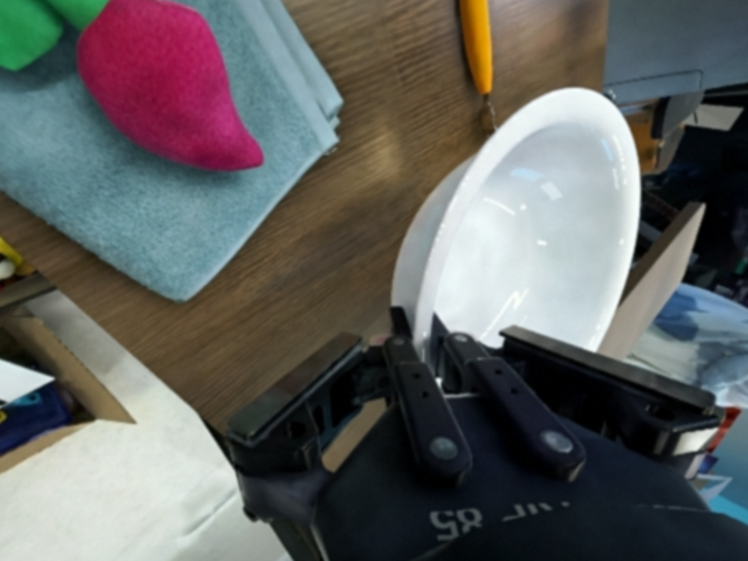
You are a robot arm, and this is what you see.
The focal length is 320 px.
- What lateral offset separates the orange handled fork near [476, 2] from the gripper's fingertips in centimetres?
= right by 7.2
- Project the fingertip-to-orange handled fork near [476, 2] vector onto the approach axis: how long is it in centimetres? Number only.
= 16.8
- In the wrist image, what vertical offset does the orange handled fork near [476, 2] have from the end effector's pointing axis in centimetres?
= up by 20.3
